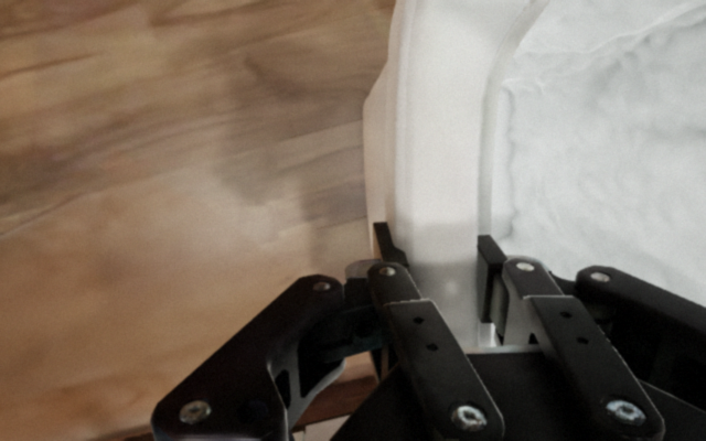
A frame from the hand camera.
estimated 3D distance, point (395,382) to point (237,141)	0.659 metres
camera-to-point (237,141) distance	0.703 metres
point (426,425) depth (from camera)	0.078 metres
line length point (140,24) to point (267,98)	0.209 metres
